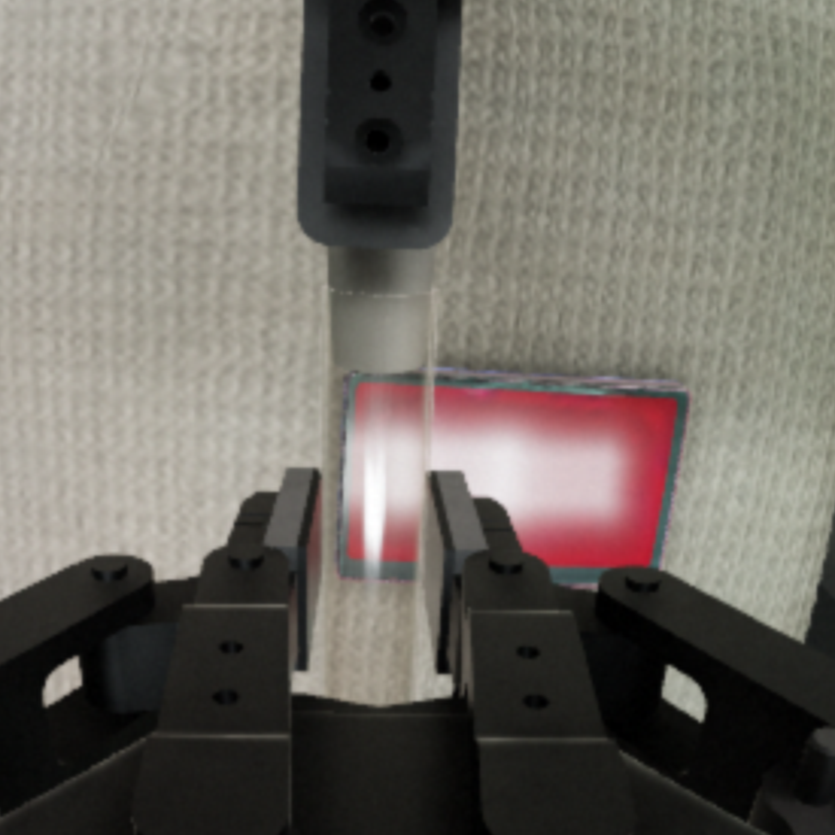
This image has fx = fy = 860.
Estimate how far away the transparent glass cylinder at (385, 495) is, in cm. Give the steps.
Real size: about 1.8 cm
Edges: (322, 494), (427, 496)
Size in pixels = sqrt((427 - 322)^2 + (496 - 494)^2) = 105 px
Distance = focal length * real size / size in pixels = 860 * 1.8 / 105 = 14.7 cm
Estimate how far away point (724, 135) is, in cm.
28.2
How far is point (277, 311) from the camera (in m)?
0.295
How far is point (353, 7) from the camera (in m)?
0.105
